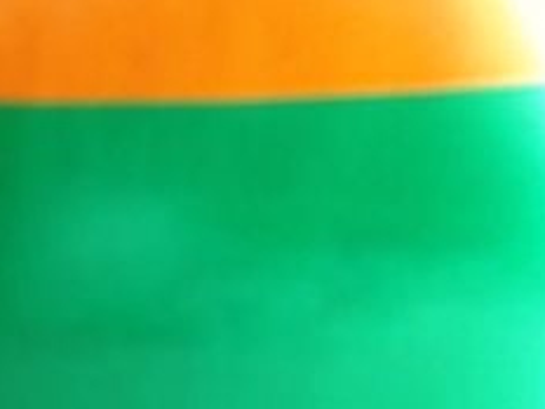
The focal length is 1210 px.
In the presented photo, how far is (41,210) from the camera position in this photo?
0.036 m

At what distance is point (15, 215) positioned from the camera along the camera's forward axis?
0.119ft

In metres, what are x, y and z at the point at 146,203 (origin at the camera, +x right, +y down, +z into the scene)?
(-0.004, 0.000, 0.036)

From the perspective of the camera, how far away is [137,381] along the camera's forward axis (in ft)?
0.121

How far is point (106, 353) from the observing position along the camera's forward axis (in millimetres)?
37

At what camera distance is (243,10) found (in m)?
0.037

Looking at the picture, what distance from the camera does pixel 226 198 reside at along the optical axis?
1.42 inches

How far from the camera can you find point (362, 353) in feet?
0.122

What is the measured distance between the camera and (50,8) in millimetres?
37

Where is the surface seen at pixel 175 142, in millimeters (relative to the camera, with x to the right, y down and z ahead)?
(-3, -2, 36)

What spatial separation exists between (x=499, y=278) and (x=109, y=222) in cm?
1.2

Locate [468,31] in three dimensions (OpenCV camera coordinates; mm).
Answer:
(6, -6, 38)

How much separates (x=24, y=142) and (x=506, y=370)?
17 millimetres

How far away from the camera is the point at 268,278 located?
36 millimetres
